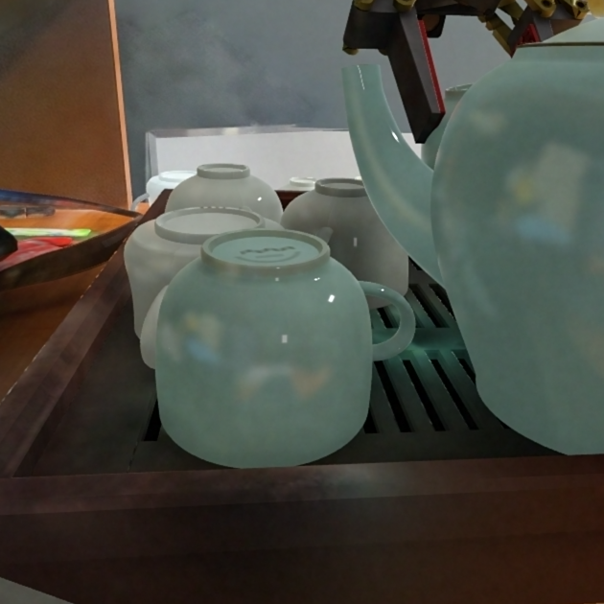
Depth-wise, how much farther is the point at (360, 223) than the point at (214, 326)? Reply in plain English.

Just about 93 mm.

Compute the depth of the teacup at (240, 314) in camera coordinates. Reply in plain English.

I'd say 132 mm.

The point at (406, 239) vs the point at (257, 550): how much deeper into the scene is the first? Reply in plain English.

by 50 mm

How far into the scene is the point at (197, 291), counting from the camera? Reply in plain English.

Close to 139 mm.

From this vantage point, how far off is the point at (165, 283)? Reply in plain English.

The depth is 183 mm.

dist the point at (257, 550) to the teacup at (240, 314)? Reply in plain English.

About 55 mm, straight-line.

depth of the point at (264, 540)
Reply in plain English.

Looks like 126 mm.

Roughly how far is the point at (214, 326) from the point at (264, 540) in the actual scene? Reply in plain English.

About 49 mm, straight-line.

